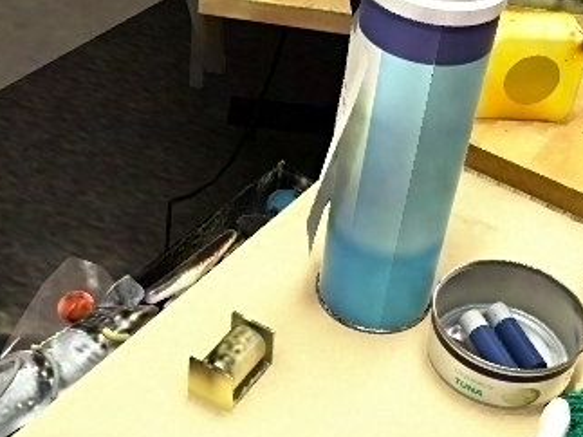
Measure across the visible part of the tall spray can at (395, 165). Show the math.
Physical span ≈ 7.2 cm
Opposite edges: (328, 150), (460, 180)
Apparent span = √((460 - 328)² + (180 - 150)²) = 135 px
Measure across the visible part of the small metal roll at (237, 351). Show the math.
Physical span ≈ 4.9 cm
Opposite edges: (199, 397), (261, 324)
Apparent span = √((261 - 199)² + (397 - 324)²) = 96 px
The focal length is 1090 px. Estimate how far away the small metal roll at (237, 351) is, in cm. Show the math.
Depth = focal length · physical span / apparent span = 1090 · 4.9 / 96 = 55.6 cm
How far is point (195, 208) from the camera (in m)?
2.07
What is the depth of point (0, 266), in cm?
188.5
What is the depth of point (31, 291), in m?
1.85
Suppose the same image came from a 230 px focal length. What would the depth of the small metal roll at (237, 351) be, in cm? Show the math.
Depth = focal length · physical span / apparent span = 230 · 4.9 / 96 = 11.7 cm
